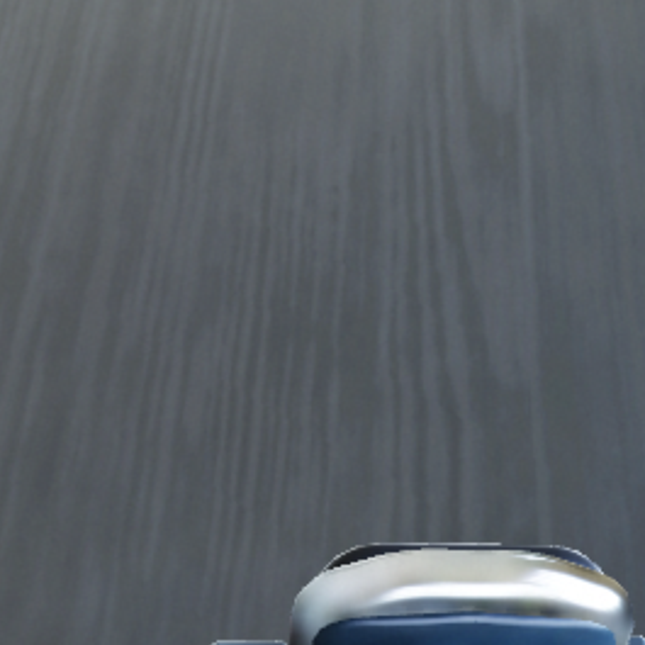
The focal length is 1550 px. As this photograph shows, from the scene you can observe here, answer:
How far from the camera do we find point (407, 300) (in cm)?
36.2

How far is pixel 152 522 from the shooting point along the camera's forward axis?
1.060 ft

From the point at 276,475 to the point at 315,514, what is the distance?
14 mm

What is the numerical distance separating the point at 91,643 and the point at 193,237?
0.118m

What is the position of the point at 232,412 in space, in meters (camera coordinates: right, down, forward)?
(-0.020, 0.020, 0.343)

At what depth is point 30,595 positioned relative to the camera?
0.313 metres

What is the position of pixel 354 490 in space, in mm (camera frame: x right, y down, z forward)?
(7, 35, 324)

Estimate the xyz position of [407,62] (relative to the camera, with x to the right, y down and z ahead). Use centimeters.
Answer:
(2.2, -6.9, 42.4)

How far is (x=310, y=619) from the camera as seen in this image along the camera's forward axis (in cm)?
12.0

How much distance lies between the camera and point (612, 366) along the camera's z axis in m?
0.342

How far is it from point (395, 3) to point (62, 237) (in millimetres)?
121

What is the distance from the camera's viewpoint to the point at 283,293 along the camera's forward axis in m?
0.367

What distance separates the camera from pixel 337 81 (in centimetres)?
42.1

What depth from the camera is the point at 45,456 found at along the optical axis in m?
0.339

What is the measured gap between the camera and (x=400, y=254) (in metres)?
0.373
